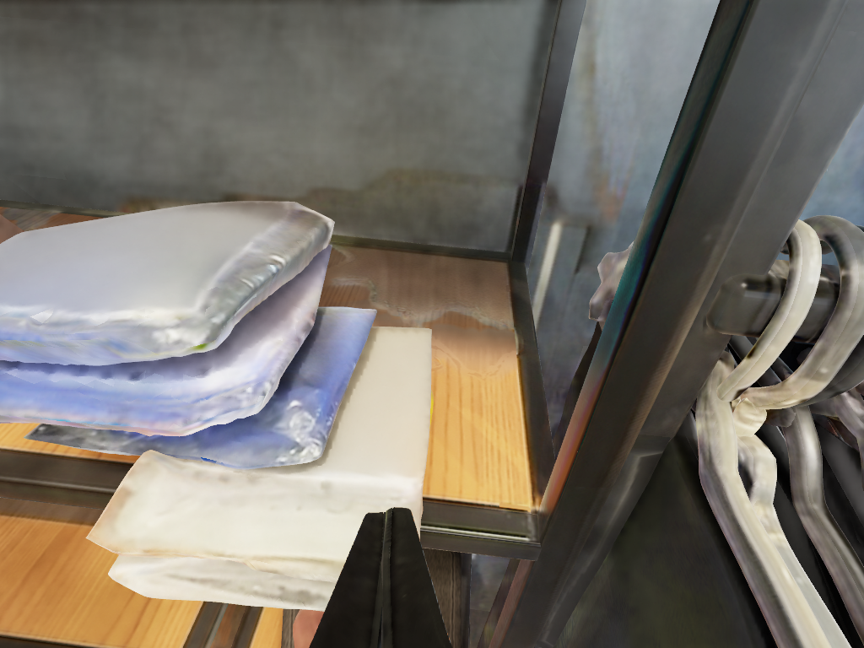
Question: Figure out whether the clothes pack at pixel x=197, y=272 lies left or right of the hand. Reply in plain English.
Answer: Easy: left.

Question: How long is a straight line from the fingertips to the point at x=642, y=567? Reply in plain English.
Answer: Around 220mm to the point at x=642, y=567.

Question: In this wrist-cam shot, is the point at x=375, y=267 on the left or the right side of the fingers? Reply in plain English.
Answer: Left, I think.

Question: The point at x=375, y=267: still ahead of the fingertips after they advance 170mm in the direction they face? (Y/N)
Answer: Y.

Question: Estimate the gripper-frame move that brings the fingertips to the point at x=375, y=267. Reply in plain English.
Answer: You'd move 29mm left, 101mm down and 393mm forward.

